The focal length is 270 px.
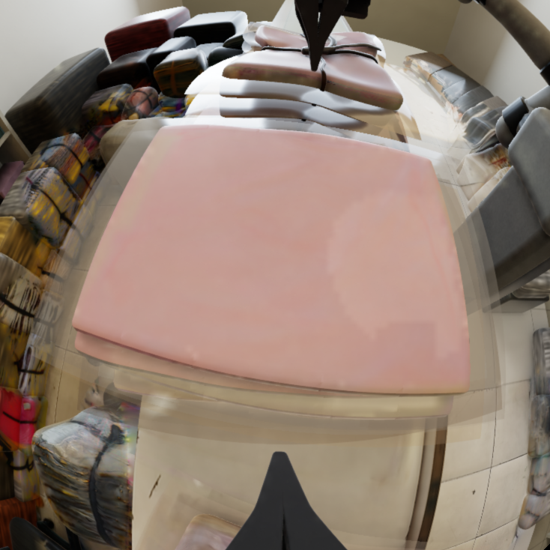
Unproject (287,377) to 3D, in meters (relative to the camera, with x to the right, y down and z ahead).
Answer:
(0.008, 0.062, 0.154)

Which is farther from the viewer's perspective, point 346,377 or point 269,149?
point 269,149

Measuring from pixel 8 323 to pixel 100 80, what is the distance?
1.39 metres

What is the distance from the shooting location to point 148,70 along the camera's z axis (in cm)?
107.6

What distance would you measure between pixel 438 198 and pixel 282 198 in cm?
15.0

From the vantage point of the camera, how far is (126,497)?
25.4cm

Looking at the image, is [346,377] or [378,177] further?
[378,177]

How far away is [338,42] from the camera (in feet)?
1.17

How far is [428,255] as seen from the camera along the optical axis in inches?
7.48

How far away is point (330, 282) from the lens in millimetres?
180

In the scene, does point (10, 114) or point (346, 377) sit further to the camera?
point (10, 114)

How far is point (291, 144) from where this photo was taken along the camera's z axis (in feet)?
0.78

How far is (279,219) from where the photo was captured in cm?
20.0

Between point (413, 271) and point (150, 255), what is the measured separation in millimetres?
197

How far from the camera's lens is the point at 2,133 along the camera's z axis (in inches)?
28.75

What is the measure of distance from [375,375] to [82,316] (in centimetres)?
21.2

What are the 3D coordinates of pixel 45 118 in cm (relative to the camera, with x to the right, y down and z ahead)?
(-114.3, -77.9, 82.1)
